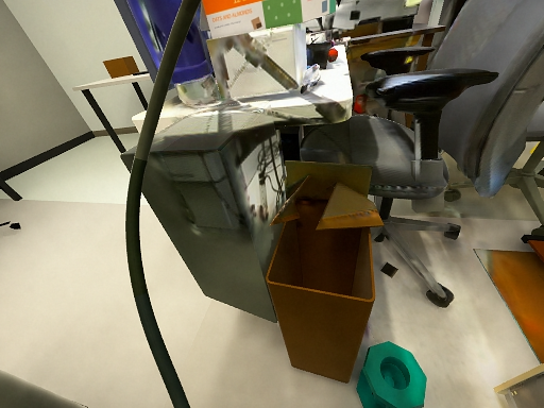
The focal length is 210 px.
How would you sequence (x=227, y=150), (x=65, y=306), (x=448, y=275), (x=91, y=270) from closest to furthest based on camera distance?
(x=227, y=150)
(x=448, y=275)
(x=65, y=306)
(x=91, y=270)

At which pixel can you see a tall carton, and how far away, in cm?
[315,295], 37.5 cm

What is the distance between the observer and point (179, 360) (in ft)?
2.554

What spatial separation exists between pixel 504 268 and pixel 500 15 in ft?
2.857

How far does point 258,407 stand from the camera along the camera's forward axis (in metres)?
0.650

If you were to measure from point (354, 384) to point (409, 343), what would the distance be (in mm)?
232

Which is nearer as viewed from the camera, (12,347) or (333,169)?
(333,169)

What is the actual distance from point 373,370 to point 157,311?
85.6 cm

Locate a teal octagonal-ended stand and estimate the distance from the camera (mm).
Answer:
(396, 373), 553 mm

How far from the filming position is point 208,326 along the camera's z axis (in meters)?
0.856

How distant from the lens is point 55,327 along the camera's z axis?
3.115 ft

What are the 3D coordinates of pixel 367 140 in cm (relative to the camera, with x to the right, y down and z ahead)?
(37.4, -24.8, 84.4)

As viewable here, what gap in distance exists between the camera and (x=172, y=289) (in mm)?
1014

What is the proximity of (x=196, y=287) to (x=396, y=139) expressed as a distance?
1.058m

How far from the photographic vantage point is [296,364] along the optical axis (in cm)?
68.3

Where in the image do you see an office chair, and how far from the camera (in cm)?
(482, 122), 52.1 cm

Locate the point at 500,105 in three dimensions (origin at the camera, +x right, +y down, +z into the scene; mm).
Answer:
(525, -225, 492)

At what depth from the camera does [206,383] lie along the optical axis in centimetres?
71.5

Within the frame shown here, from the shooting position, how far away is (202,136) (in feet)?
1.044

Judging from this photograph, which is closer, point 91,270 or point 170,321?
point 170,321
